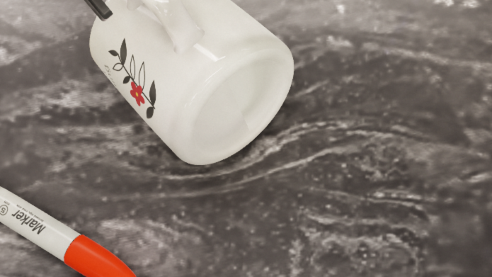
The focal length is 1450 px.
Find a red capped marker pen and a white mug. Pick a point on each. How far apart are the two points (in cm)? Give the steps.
Red capped marker pen: pixel (52, 232), depth ≈ 95.9 cm
White mug: pixel (216, 67), depth ≈ 89.6 cm
Gap in the image plane ≈ 15.5 cm
Depth gap = 95.9 - 89.6 = 6.3 cm
Distance = sqrt(gap in the image plane^2 + depth gap^2) = sqrt(15.5^2 + 6.3^2) = 16.7 cm
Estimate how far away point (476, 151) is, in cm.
95.1
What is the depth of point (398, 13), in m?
1.00
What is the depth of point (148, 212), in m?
0.97
